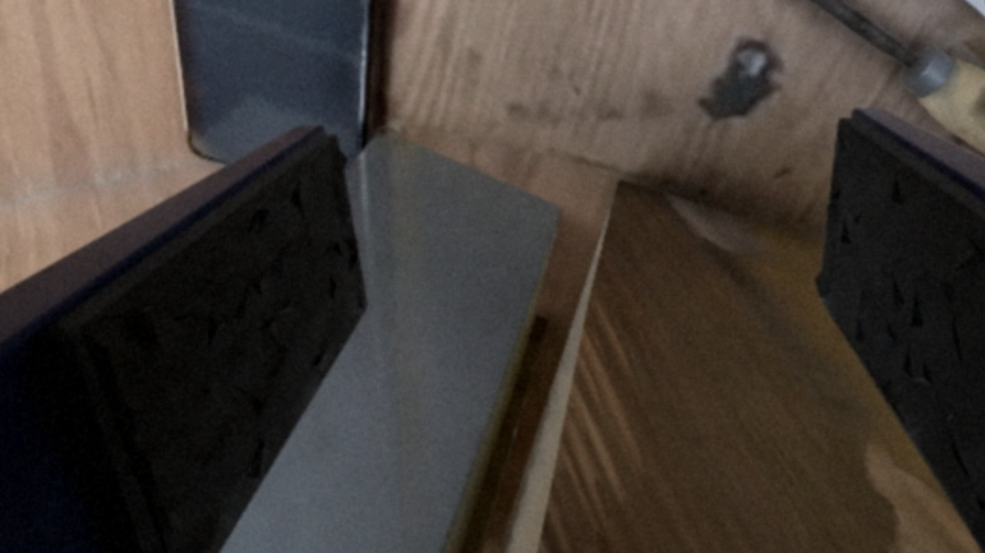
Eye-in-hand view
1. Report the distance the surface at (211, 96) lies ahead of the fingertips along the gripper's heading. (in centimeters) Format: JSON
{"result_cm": 20.5}
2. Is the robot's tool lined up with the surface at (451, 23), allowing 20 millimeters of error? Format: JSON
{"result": false}
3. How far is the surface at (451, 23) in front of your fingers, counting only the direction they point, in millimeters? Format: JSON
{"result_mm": 189}
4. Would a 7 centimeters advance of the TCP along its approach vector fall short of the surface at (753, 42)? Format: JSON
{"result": true}
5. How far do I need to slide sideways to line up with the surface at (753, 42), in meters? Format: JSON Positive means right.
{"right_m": 0.058}
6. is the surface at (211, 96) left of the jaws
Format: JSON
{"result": true}
